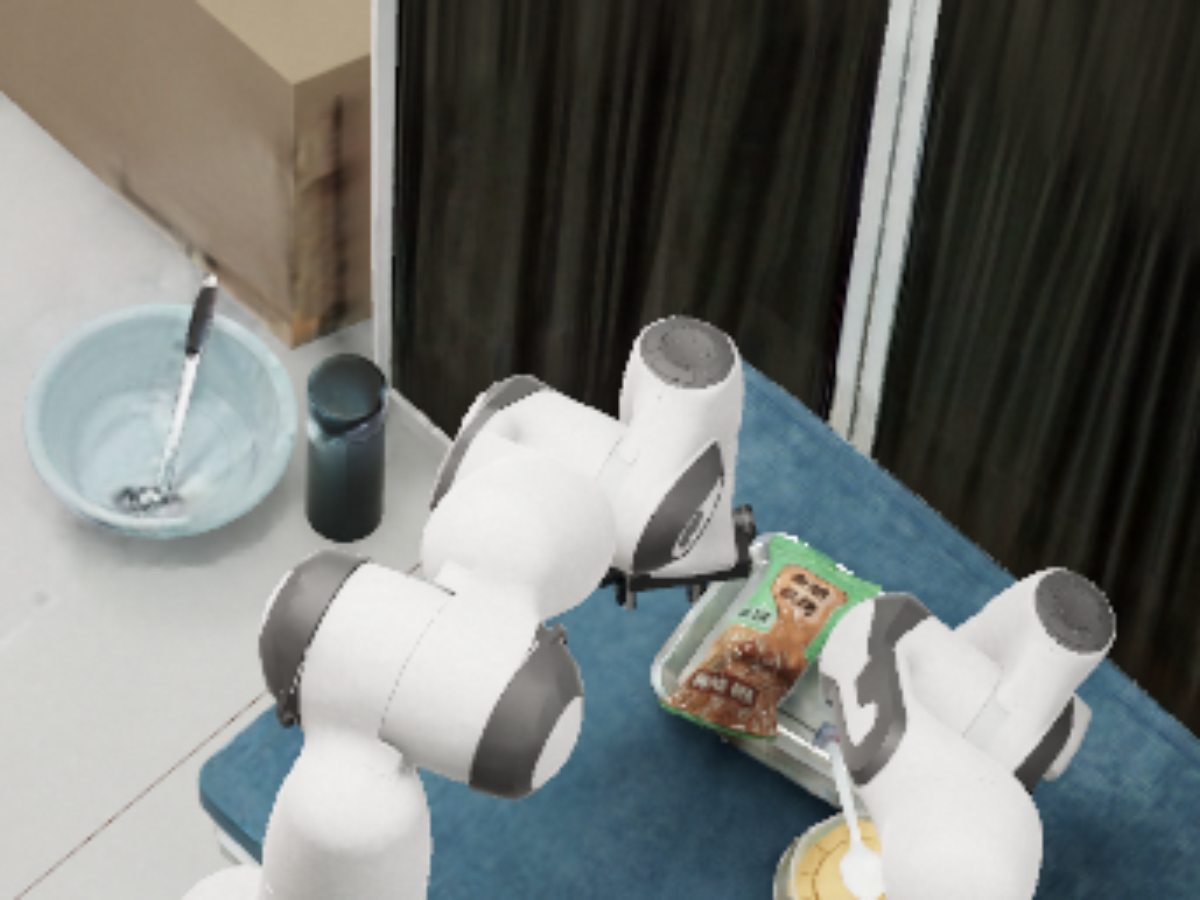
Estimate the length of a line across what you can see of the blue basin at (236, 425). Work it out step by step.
True size ≈ 25.6 cm
Opposite edges: (20, 421), (297, 421)
Size in the image = 297 − 20 = 277 px
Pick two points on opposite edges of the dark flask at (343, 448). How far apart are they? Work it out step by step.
True size ≈ 7.2 cm
Opposite edges: (305, 448), (383, 448)
Size in the image = 383 − 305 = 78 px
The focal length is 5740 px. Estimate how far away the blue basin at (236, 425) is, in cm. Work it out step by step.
Depth = focal length × true size / size in the image = 5740 × 25.6 / 277 = 530.5 cm
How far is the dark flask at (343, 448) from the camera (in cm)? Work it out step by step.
Depth = focal length × true size / size in the image = 5740 × 7.2 / 78 = 529.8 cm
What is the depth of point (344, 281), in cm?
544.0
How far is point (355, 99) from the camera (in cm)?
518.9
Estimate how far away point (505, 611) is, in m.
3.733
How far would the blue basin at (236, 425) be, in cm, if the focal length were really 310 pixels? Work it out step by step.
Depth = focal length × true size / size in the image = 310 × 25.6 / 277 = 28.6 cm
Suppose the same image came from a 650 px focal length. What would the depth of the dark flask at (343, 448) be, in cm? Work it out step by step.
Depth = focal length × true size / size in the image = 650 × 7.2 / 78 = 60.0 cm
